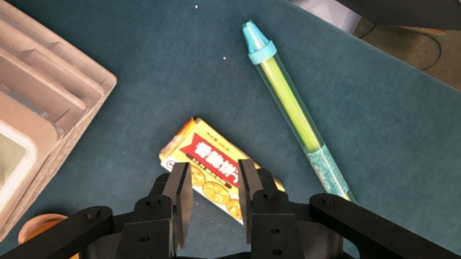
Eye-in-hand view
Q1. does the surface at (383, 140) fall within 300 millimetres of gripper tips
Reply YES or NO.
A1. NO.

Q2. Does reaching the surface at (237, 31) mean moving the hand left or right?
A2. Right.

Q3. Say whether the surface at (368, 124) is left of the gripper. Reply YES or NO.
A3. NO.

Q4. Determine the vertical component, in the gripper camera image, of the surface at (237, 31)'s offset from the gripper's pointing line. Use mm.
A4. 71 millimetres up.

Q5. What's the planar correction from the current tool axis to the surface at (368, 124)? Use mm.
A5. 206 millimetres right; 49 millimetres down.

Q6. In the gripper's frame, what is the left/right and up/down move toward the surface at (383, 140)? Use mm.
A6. 232 millimetres right; 74 millimetres down.

